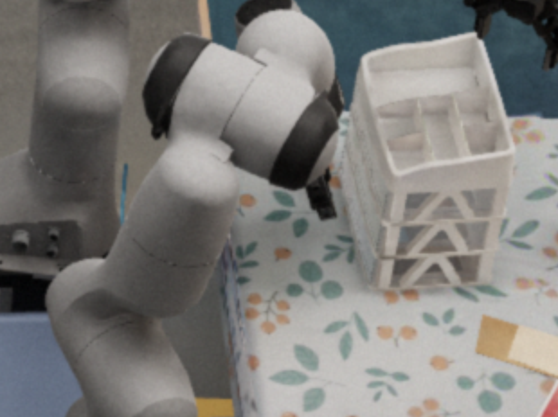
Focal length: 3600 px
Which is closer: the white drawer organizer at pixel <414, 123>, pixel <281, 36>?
Pixel <281, 36>
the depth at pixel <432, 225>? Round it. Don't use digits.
Four hundred forty-nine centimetres
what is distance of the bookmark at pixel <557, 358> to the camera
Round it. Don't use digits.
Four hundred fifty-two centimetres
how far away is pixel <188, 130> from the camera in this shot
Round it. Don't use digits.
Three hundred eighty-two centimetres
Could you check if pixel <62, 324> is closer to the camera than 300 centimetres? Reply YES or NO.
NO
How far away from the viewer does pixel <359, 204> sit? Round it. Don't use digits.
Four hundred fifty-eight centimetres
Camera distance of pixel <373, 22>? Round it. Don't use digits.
Four hundred ninety-one centimetres
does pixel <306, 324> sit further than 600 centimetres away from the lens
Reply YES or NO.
NO
